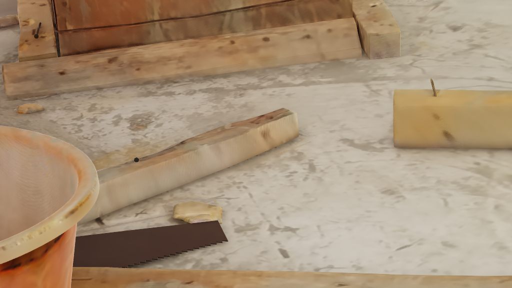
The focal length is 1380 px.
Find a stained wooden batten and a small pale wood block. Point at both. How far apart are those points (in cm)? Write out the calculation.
Stained wooden batten: pixel (164, 163), depth ≈ 149.9 cm
Small pale wood block: pixel (191, 210), depth ≈ 145.4 cm
Gap across the image ≈ 5.8 cm
Depth gap = 149.9 - 145.4 = 4.5 cm
Distance = √(gap across the image² + depth gap²) = √(5.8² + 4.5²) = 7.3 cm
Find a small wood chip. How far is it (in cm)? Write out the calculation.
Location: (32, 108)
Opposite edges: (16, 108), (44, 108)
Apparent span = 44 - 16 = 28 px
Actual span ≈ 3.7 cm
Depth = focal length · actual span / apparent span = 1380 · 3.7 / 28 = 182.4 cm
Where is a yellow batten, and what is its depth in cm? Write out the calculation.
Location: (469, 117)
Opposite edges: (452, 147), (453, 89)
Apparent span = √((453 - 452)² + (147 - 89)²) = 58 px
Actual span ≈ 6.6 cm
Depth = focal length · actual span / apparent span = 1380 · 6.6 / 58 = 157.0 cm
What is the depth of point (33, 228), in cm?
101.2
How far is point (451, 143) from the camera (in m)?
1.564
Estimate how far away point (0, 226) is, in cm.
121.3
